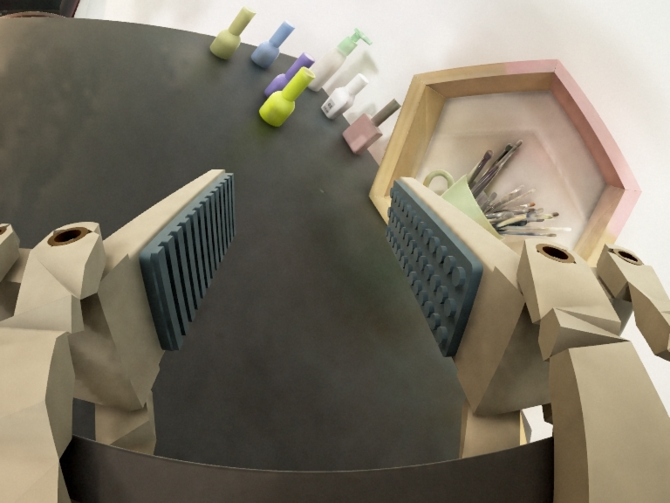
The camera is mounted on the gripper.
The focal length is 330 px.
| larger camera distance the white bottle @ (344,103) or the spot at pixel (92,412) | The white bottle @ (344,103) |
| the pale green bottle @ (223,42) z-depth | 0.316 m |
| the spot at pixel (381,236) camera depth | 0.374 m |
